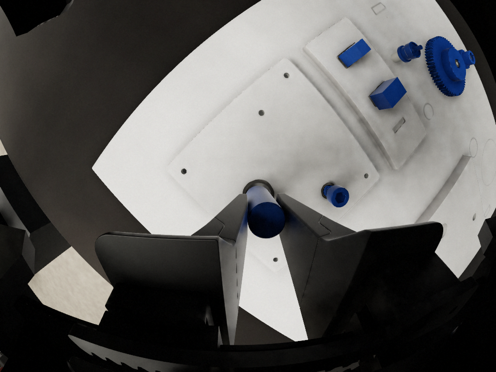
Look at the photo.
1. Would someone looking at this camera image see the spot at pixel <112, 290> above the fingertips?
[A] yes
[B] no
B
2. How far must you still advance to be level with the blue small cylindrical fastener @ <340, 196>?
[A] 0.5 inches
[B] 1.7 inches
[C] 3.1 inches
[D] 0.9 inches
A
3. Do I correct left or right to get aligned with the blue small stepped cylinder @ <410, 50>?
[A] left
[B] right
B
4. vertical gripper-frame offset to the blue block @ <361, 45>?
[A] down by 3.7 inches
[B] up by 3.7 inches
B
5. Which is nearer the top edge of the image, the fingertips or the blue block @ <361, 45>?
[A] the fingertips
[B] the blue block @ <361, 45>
B
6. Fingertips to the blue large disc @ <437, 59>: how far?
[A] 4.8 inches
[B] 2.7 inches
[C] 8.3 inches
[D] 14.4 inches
C
